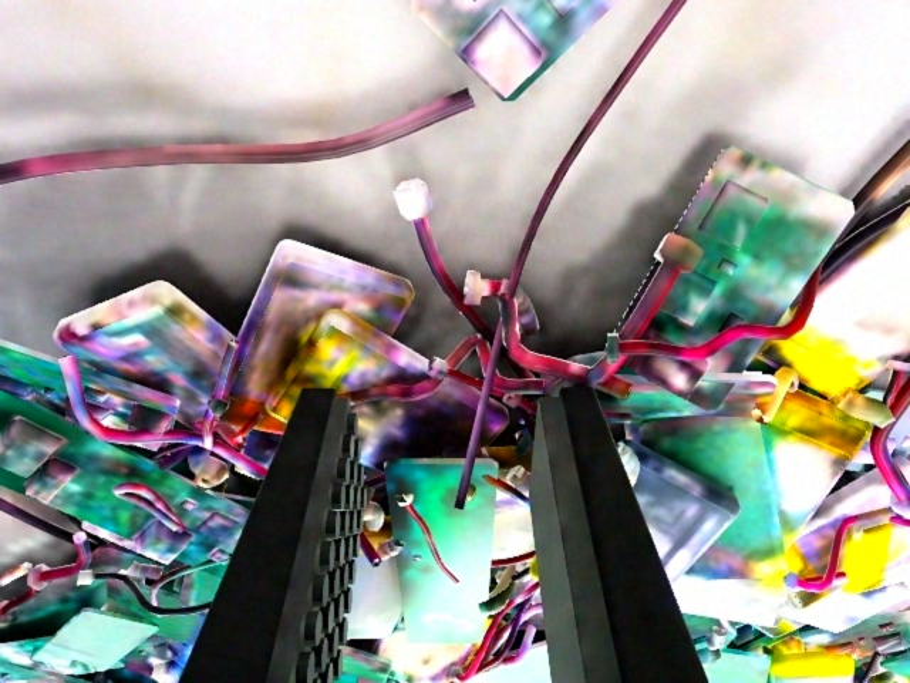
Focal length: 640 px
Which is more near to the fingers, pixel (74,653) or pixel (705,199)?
Pixel (705,199) is nearest.
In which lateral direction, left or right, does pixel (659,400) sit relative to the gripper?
For pixel (659,400), it's right.
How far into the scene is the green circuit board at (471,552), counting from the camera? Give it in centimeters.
Looks like 11.3 centimetres.
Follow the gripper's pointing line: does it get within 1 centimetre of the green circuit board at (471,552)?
nope
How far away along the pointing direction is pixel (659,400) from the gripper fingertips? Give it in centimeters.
Pixel (659,400): 0.9 centimetres.
